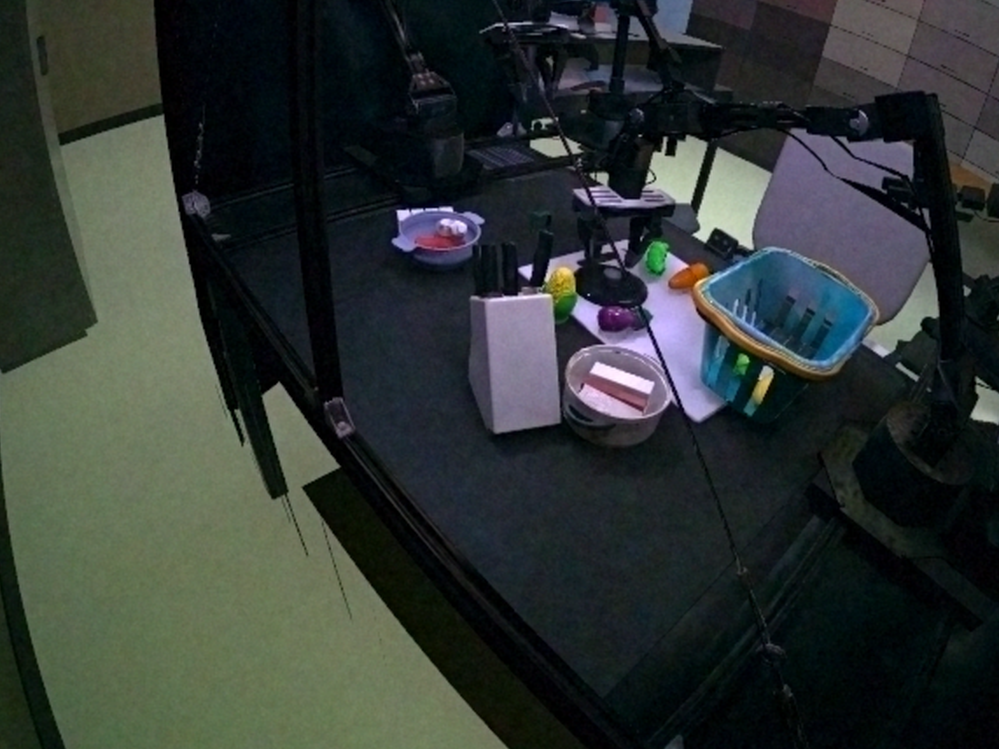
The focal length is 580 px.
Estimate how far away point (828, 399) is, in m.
0.733
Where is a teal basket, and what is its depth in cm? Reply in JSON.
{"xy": [760, 347], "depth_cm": 56.3}
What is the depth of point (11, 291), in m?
1.338
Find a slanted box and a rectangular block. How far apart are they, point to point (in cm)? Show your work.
Slanted box: at (499, 375), depth ≈ 57.1 cm
Rectangular block: at (599, 373), depth ≈ 64.2 cm
Difference in the image plane ≈ 10.6 cm
Depth difference = 64.2 - 57.1 = 7.1 cm
Straight-line distance = sqrt(difference in the image plane^2 + depth difference^2) = sqrt(10.6^2 + 7.1^2) = 12.8 cm
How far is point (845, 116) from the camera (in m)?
0.440
